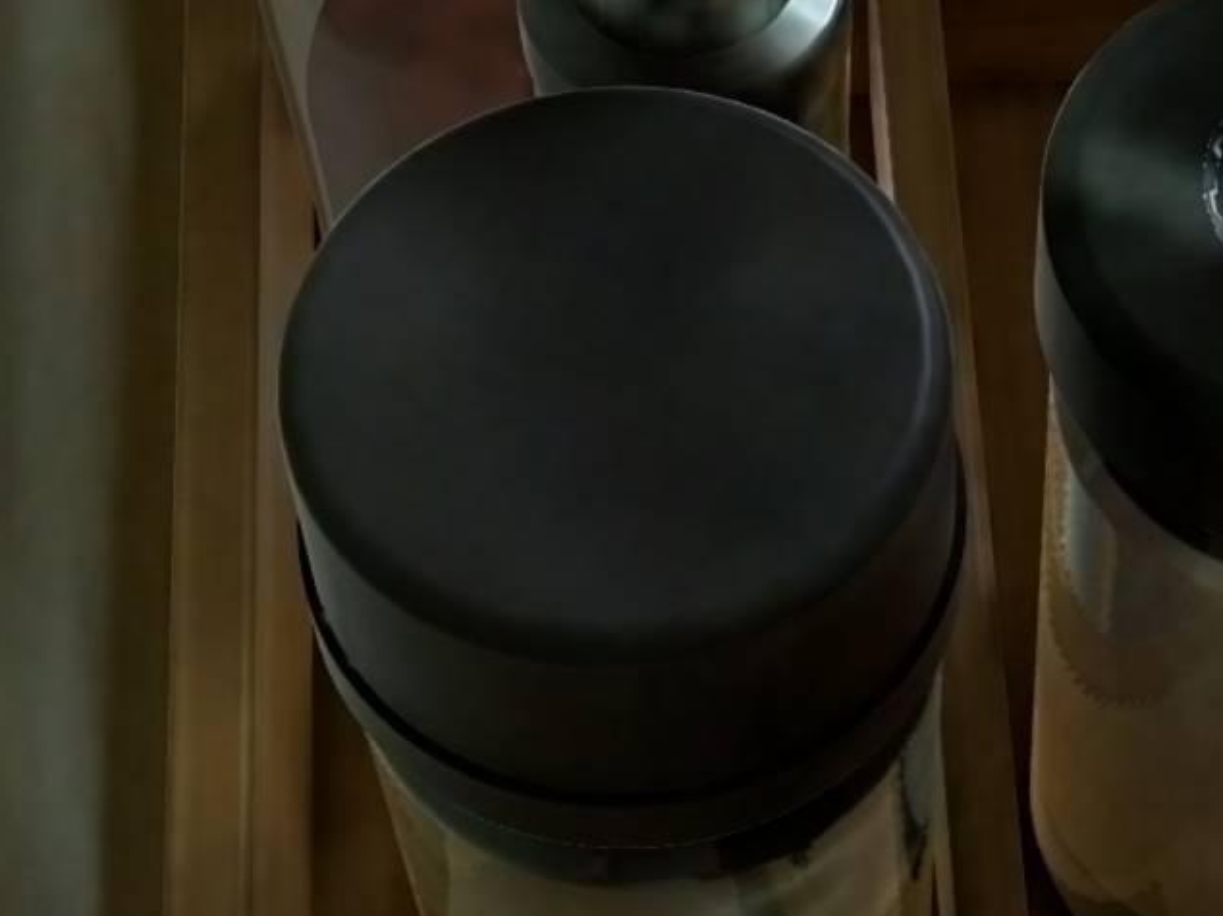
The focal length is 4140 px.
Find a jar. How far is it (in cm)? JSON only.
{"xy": [523, 625], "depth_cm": 26.2}
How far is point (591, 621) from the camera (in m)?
0.262
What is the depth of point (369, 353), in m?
0.273
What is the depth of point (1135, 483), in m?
0.314
